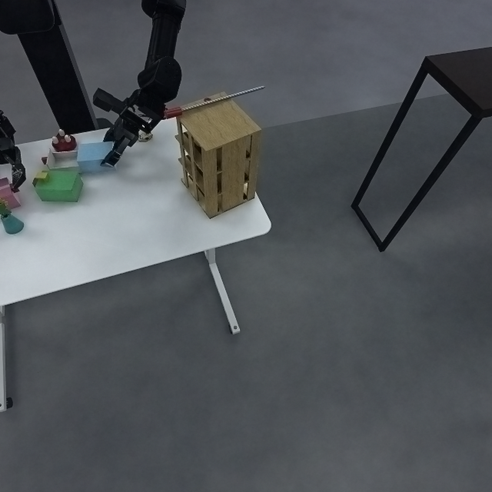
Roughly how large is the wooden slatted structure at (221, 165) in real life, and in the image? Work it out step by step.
Real size ~ 30.0 cm
Edges: (213, 103), (228, 210)
Apparent size = sqrt((228 - 213)**2 + (210 - 103)**2) = 108 px
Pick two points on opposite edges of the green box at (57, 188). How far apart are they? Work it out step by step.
Real size ~ 9.1 cm
Edges: (57, 201), (58, 170)
Apparent size = sqrt((58 - 57)**2 + (201 - 170)**2) = 31 px
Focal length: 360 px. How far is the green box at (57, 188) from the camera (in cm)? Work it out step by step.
Distance = focal length * real size / apparent size = 360 * 9.1 / 31 = 105.7 cm
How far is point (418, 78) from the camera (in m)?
1.470
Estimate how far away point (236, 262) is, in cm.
191.2
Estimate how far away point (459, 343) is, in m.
1.728
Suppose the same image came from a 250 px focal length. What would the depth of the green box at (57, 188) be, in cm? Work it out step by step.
Distance = focal length * real size / apparent size = 250 * 9.1 / 31 = 73.4 cm
